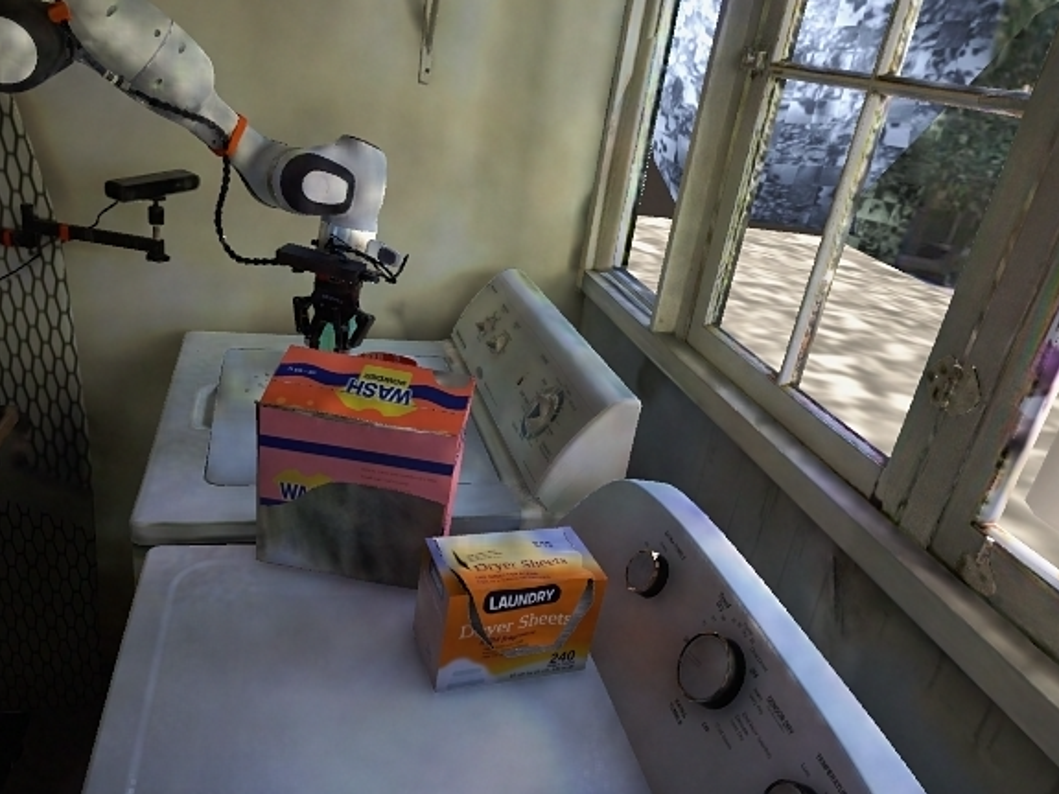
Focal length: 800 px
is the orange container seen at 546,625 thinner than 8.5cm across nope
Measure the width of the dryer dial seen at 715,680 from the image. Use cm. 7.0
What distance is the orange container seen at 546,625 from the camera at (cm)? 84.1
